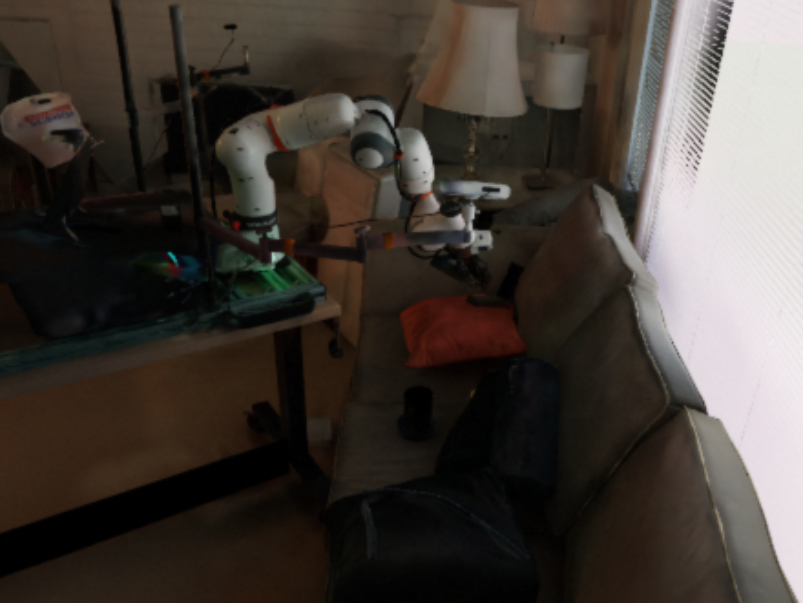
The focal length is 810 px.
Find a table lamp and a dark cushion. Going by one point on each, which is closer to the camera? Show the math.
Table lamp: pixel (464, 68), depth: about 312.6 cm
Dark cushion: pixel (382, 572), depth: about 162.7 cm
Compare the depths: 162.7 < 312.6
Closer to the camera: dark cushion
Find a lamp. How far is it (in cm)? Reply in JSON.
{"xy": [564, 6], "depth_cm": 354.2}
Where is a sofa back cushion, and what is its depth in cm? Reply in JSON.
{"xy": [625, 368], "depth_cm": 187.6}
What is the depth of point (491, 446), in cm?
203.7
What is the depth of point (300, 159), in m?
3.955
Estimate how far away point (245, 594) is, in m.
2.261
